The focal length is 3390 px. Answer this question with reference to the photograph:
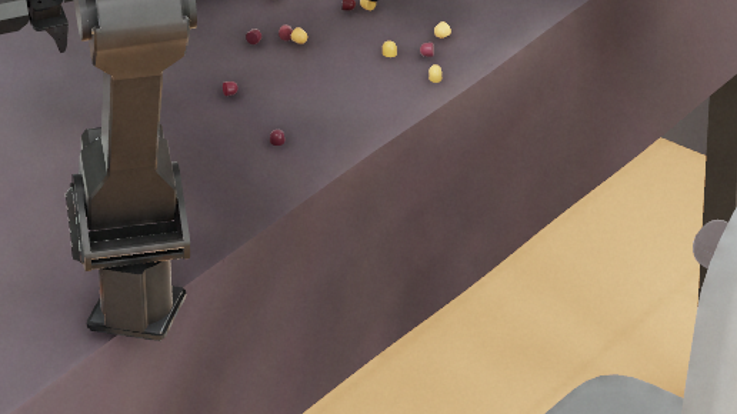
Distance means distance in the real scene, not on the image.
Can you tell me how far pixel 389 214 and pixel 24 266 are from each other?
0.35 meters

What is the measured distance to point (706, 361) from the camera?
2.54 m

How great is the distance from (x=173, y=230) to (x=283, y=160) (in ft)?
0.76

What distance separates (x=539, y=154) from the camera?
3.12 metres

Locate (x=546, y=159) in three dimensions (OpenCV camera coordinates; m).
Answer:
(0.165, -0.044, 3.139)

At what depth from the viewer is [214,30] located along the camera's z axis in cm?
305.9

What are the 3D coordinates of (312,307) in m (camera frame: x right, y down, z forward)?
(-0.048, 0.086, 2.906)

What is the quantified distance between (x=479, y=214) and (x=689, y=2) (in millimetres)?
346

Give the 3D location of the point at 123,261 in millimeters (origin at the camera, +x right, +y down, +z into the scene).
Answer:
(-191, 43, 2645)

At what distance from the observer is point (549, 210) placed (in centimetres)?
317.8

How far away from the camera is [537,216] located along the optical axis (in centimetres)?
316.4

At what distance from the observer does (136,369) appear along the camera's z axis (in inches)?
107.24

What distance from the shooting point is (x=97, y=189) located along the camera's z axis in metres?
2.61

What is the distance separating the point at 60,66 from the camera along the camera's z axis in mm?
3012

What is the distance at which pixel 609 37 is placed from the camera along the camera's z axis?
10.340 feet

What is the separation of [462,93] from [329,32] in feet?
0.51
